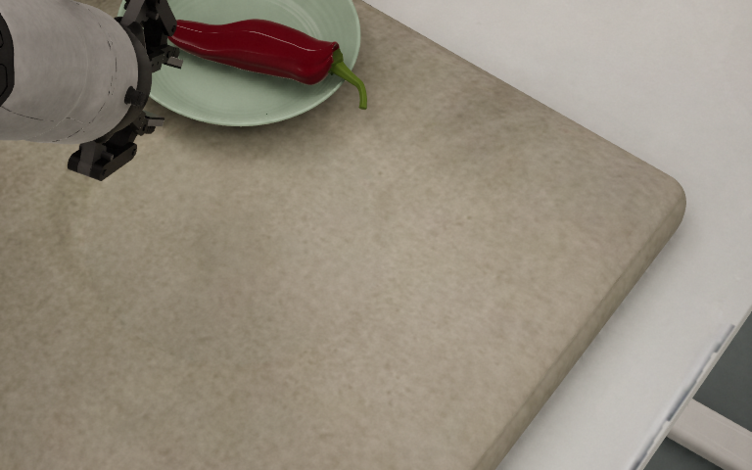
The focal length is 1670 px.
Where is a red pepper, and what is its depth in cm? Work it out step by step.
Location: (267, 37)
Endpoints: (266, 74), (282, 24)
Size in pixels = √((282 − 266)² + (74 − 24)²) = 52 px
Real size ≈ 4.1 cm
Depth = focal length × real size / size in pixels = 1670 × 4.1 / 52 = 131.7 cm
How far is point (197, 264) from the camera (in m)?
1.231
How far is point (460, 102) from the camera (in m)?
1.338
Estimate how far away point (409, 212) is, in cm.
127.1
